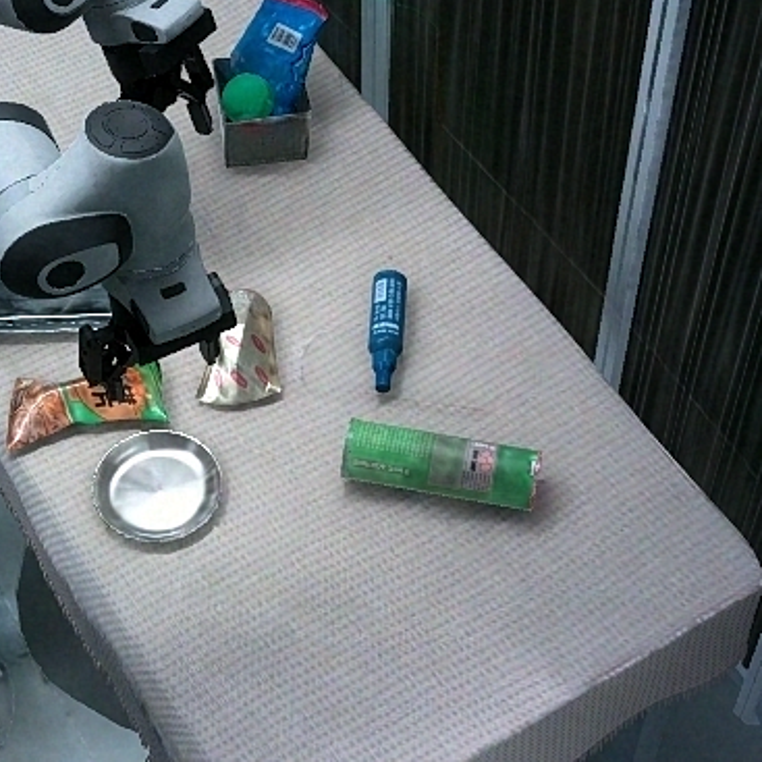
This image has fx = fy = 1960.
Question: Give me the width of the green ball at 235,104, please.
Answer: Approximately 0.06 m.

Question: Looking at the green chip can at 434,472, how wide is it?
Answer: 0.06 m, roughly.

Question: What is the width of the silver plate at 173,501?
Answer: Around 0.14 m, I'd say.

